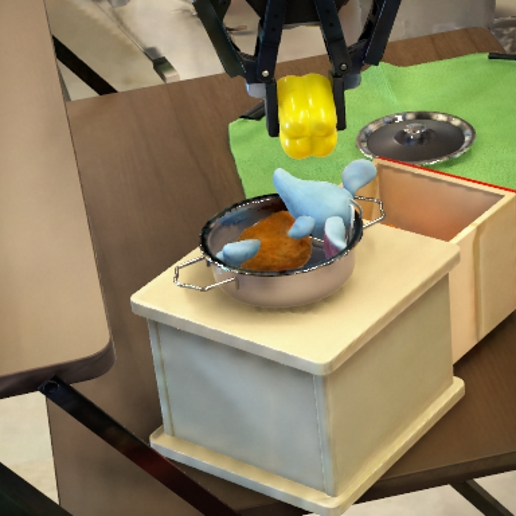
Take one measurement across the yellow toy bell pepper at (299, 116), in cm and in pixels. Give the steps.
Physical size ≈ 3.8 cm
Edge pixels: (278, 118), (335, 114)
Size in pixels = sqrt((335 - 278)^2 + (118 - 114)^2) = 57 px
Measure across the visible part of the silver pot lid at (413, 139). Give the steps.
Physical size ≈ 9.9 cm
Edge pixels: (355, 139), (475, 139)
Size in pixels = 475 - 355 = 120 px
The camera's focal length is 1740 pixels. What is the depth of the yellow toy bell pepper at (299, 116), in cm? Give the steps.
Depth = focal length * physical size / size in pixels = 1740 * 3.8 / 57 = 116.0 cm
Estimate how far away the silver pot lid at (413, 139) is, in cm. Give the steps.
Depth = focal length * physical size / size in pixels = 1740 * 9.9 / 120 = 143.6 cm
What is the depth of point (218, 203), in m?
1.388
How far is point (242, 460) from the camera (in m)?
1.076
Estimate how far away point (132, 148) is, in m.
1.490
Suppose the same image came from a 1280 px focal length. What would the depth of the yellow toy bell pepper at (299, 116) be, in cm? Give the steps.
Depth = focal length * physical size / size in pixels = 1280 * 3.8 / 57 = 85.3 cm
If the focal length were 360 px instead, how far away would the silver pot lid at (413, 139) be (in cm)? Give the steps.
Depth = focal length * physical size / size in pixels = 360 * 9.9 / 120 = 29.7 cm
